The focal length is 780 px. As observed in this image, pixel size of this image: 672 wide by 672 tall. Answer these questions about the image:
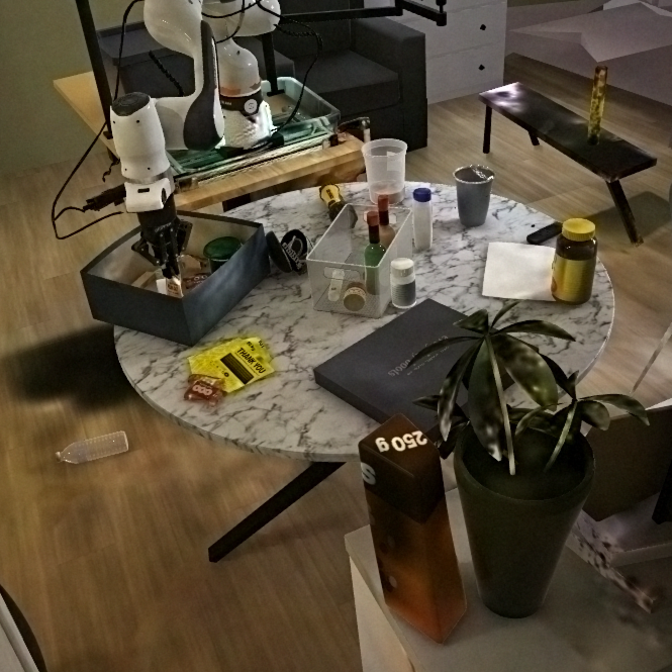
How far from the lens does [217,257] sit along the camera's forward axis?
1.70 meters

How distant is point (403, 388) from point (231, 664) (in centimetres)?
86.3

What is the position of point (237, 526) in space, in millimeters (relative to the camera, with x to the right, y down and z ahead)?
(-251, 488, 2011)

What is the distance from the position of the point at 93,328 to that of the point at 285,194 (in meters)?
1.20

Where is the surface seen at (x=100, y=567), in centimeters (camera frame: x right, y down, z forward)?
(-61.1, 60.0, 203.5)

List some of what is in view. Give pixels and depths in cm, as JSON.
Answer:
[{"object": "white paper", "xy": [510, 259], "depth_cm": 172.8}, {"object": "brown orange package", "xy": [403, 506], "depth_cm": 106.4}, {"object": "potted plant", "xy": [515, 470], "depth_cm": 106.2}]

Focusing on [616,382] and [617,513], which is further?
[616,382]

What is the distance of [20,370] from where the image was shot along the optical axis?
2757 millimetres

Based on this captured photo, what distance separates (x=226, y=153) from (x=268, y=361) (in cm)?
79.9

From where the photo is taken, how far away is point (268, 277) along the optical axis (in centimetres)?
175.4

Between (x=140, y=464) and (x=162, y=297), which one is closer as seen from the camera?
(x=162, y=297)

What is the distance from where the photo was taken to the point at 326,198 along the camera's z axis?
1.96 meters

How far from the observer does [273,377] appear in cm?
145.7

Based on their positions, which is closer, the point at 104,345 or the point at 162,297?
the point at 162,297

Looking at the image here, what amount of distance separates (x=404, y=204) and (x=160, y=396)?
0.87 m

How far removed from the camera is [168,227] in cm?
149.3

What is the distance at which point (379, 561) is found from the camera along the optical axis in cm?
117.0

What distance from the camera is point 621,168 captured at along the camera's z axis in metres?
2.81
